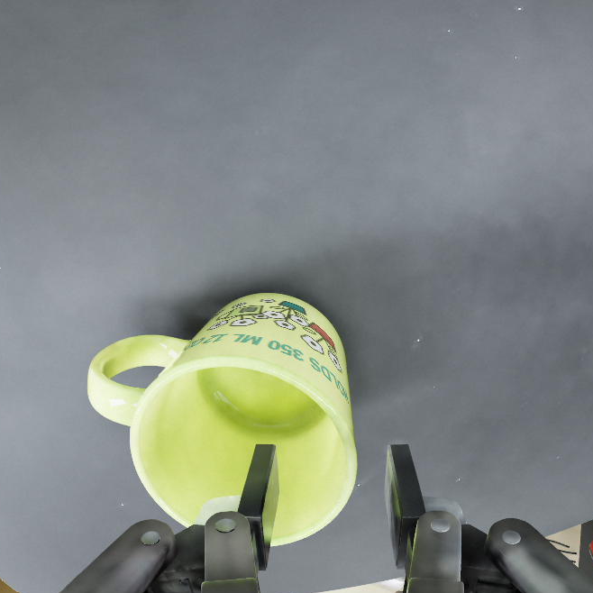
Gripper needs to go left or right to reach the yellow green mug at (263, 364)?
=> left
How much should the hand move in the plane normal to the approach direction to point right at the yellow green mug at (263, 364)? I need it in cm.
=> left by 2.2 cm, up by 3.5 cm
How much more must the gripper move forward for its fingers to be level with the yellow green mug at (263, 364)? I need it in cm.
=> 0.6 cm
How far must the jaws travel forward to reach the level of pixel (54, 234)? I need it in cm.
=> 10.3 cm
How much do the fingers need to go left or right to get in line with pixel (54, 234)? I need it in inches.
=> left by 6.4 in
